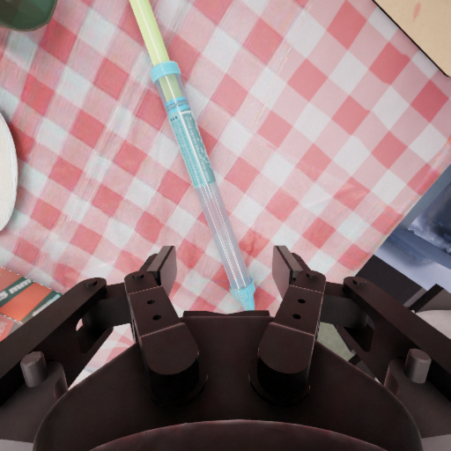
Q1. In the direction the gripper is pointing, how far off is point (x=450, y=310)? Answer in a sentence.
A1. Along the tool axis, point (x=450, y=310) sits beyond the tool tip by 5.5 inches.

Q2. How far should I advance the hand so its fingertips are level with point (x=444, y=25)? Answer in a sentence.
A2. Projected onto the approach axis, the distance from the fingertips to point (x=444, y=25) comes to 5.9 inches.

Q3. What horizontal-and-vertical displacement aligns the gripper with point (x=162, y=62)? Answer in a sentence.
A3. In the wrist camera view, aligning the jaws with point (x=162, y=62) takes a move of 2.4 inches to the left and 6.0 inches up.

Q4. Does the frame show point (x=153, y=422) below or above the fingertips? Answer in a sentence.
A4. Point (x=153, y=422) appears below the fingertips in the frame.

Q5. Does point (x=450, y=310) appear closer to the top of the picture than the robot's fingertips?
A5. No.

